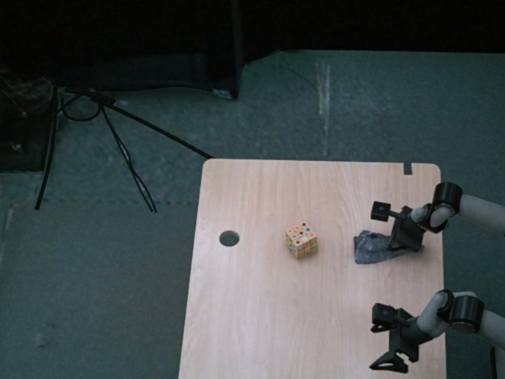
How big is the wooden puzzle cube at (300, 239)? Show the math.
True size ≈ 7.6 cm
Endpoints: (294, 226), (308, 254)
Size in the image = √((308 − 294)² + (254 − 226)²) = 31 px
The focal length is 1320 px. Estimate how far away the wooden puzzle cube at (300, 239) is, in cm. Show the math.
Depth = focal length × true size ÷ size in the image = 1320 × 7.6 ÷ 31 = 323.6 cm
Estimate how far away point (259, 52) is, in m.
4.503
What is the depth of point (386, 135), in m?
4.295
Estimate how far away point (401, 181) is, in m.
3.298
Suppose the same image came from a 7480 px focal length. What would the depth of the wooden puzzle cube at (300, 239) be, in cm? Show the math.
Depth = focal length × true size ÷ size in the image = 7480 × 7.6 ÷ 31 = 1833.8 cm
